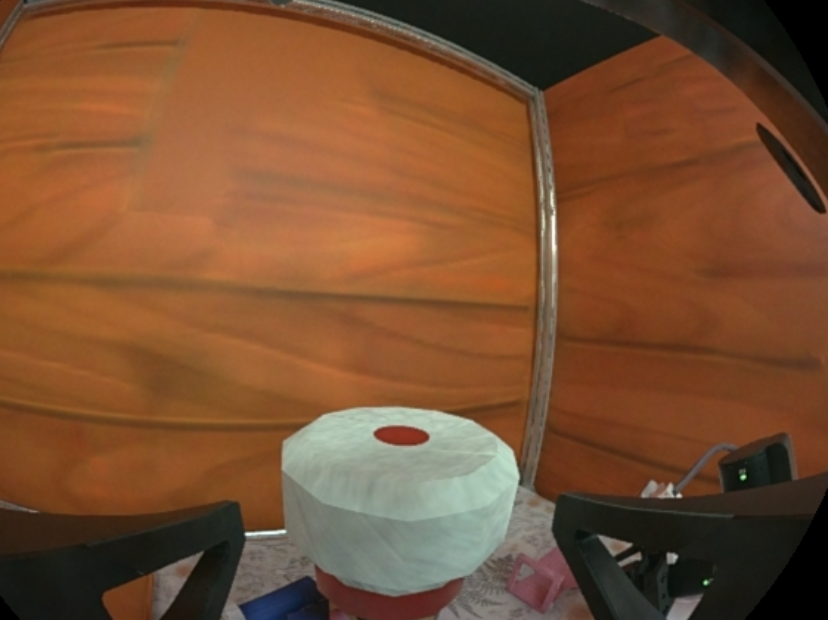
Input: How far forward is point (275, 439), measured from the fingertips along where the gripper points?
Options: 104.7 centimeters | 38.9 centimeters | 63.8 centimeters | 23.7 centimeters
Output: 38.9 centimeters
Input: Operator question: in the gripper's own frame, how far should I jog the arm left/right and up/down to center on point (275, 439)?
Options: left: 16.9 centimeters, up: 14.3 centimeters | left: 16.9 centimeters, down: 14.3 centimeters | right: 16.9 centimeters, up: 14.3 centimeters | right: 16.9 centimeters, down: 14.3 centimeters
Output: left: 16.9 centimeters, down: 14.3 centimeters
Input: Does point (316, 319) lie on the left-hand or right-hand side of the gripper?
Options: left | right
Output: left
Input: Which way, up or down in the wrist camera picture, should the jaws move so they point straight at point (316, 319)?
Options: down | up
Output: up
